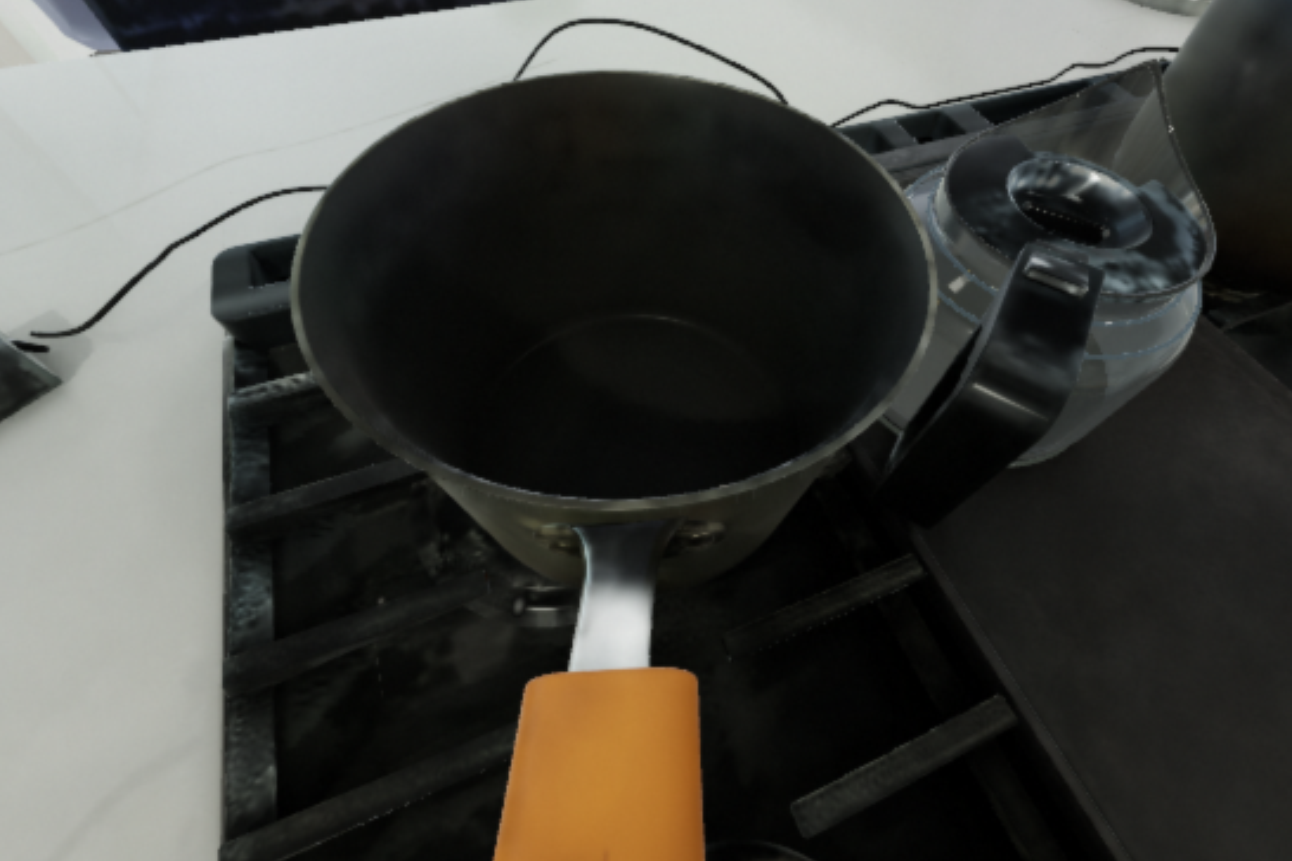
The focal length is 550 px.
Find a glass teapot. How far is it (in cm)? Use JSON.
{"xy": [1092, 256], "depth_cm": 18.6}
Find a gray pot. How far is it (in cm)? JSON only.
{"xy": [725, 318], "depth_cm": 26.8}
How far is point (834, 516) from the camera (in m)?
0.26
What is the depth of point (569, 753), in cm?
7.3
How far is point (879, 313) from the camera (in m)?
0.17
